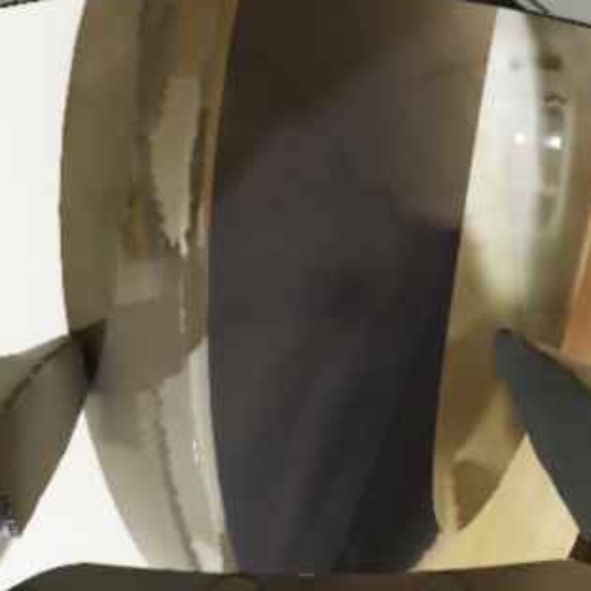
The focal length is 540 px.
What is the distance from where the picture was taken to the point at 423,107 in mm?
119

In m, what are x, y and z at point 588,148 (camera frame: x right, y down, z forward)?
(0.249, -0.129, 0.405)

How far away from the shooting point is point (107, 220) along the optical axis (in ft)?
0.311

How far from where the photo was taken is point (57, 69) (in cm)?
10.1

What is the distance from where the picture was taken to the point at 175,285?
9.2 centimetres

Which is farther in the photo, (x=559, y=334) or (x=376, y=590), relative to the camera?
(x=559, y=334)

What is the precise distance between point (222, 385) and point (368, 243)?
44 mm

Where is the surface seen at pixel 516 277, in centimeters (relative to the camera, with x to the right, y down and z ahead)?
(19.1, -1.8, 44.3)

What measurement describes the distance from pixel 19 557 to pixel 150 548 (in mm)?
36

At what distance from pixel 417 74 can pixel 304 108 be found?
3.6 centimetres

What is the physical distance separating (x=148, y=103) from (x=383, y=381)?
8.7cm

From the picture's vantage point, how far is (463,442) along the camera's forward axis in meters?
0.346

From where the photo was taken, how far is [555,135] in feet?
1.318

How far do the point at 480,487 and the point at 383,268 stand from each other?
26.8cm

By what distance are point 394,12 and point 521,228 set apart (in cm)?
37.9

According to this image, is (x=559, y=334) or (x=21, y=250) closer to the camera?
(x=21, y=250)

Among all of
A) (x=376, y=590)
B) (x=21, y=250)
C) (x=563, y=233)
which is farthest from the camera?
(x=563, y=233)

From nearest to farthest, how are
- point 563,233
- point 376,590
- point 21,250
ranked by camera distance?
1. point 376,590
2. point 21,250
3. point 563,233

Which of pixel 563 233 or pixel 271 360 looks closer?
pixel 271 360

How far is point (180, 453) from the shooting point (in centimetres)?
10.5

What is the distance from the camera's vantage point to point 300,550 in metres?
0.136

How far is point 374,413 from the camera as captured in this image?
13.7 cm

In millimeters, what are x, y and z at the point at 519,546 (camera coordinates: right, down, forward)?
(277, 294, 563)
